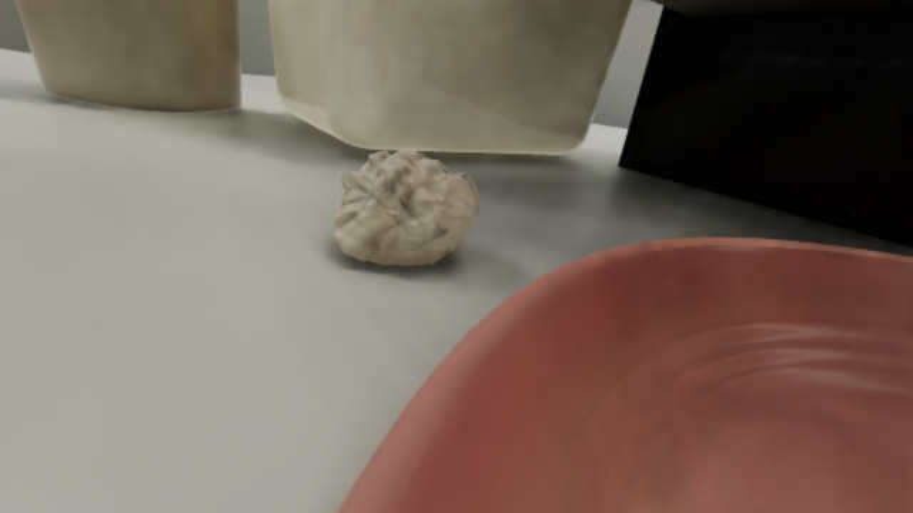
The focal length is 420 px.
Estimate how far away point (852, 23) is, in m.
0.234
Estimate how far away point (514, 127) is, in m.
0.298
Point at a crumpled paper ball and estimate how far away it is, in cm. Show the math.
Position in the image: (401, 228)
Edge pixels: (342, 197), (471, 220)
Size in the image = √((471 − 342)² + (220 − 197)²) = 131 px
Actual size ≈ 3.7 cm
Depth = focal length × actual size / size in the image = 420 × 3.7 / 131 = 11.9 cm
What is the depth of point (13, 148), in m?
0.174
